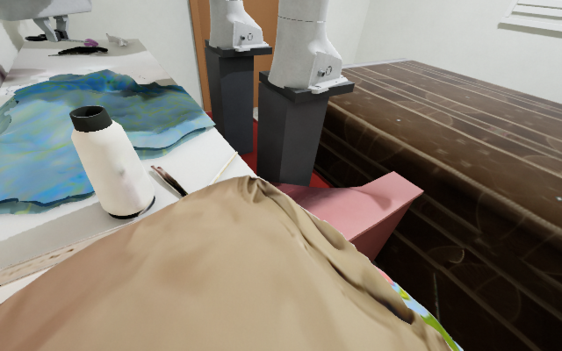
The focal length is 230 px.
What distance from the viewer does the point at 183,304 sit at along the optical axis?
10.8cm

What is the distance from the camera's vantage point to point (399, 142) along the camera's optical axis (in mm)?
822

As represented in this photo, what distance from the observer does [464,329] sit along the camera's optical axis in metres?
0.798

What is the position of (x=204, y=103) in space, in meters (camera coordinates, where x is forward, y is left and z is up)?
(2.273, 0.765, 0.712)

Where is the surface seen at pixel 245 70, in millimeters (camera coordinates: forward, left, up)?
(884, 138, 406)

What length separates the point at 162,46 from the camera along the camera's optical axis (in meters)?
1.837

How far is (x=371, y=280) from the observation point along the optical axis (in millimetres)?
138

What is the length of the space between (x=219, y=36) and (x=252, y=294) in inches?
35.15

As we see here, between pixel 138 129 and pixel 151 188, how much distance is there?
6.16 inches

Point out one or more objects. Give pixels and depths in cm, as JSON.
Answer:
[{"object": "white tapered cylinder", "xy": [110, 154], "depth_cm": 20.6}, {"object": "tweezers", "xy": [175, 184], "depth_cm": 29.3}]

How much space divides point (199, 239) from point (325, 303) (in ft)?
0.255

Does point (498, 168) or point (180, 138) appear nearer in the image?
point (180, 138)

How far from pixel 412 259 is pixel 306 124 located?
69.3 centimetres

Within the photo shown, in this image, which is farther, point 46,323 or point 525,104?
point 525,104

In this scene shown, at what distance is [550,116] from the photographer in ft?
3.767

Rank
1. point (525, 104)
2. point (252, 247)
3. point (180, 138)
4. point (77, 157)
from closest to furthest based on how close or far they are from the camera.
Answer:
1. point (252, 247)
2. point (77, 157)
3. point (180, 138)
4. point (525, 104)

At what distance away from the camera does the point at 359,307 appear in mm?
122

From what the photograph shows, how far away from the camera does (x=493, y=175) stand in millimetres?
703
